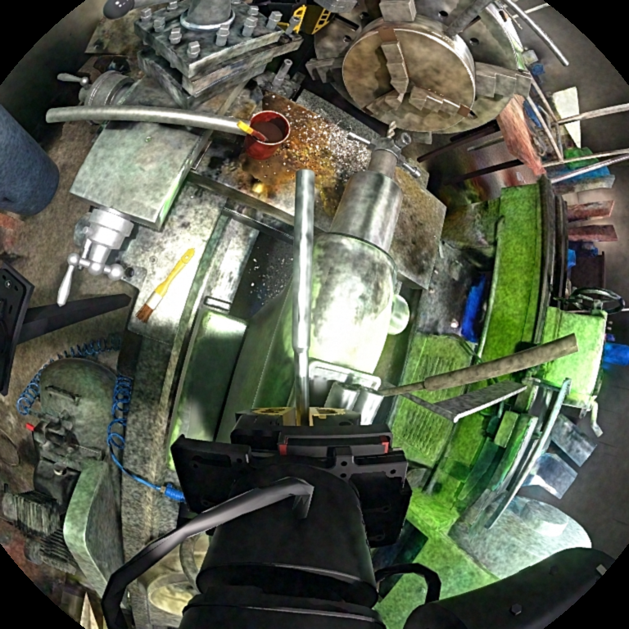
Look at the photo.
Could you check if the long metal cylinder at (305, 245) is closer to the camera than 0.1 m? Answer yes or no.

No

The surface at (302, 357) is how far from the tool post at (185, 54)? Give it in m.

0.331 m

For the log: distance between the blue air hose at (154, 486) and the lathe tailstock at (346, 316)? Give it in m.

0.529 m

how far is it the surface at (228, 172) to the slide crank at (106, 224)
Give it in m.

0.195 m

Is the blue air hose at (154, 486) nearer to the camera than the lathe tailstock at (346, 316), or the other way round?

The lathe tailstock

